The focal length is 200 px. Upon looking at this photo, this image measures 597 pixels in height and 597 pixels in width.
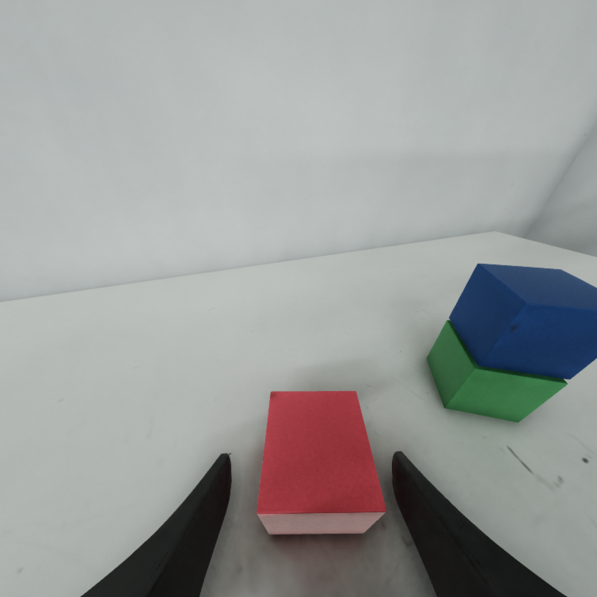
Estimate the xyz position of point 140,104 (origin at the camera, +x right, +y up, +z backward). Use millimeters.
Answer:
(-178, 219, -233)

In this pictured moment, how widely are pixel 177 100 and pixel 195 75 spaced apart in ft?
0.108

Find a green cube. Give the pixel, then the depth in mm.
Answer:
[450, 355], 156 mm

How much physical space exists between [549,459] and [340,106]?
0.424 metres

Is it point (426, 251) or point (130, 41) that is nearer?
point (130, 41)

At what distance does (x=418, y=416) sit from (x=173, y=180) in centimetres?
38.2

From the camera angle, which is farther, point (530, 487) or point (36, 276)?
point (36, 276)

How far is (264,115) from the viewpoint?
0.271 m

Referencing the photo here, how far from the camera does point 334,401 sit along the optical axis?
0.371 ft

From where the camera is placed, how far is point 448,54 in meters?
0.297

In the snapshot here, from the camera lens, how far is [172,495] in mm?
119

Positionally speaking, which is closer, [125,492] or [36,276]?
[125,492]

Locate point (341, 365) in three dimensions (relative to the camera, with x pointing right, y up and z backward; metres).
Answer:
(0.042, -0.064, -0.192)

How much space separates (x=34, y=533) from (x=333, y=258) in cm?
41.3

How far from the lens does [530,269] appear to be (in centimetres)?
13.3

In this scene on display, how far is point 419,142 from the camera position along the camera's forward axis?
35.2cm

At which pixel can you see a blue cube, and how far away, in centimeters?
(539, 318), 10.5 centimeters

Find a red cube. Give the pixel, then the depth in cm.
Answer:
[302, 459], 9.1 cm

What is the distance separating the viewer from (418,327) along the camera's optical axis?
9.19 inches

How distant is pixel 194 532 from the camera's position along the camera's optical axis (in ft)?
0.251
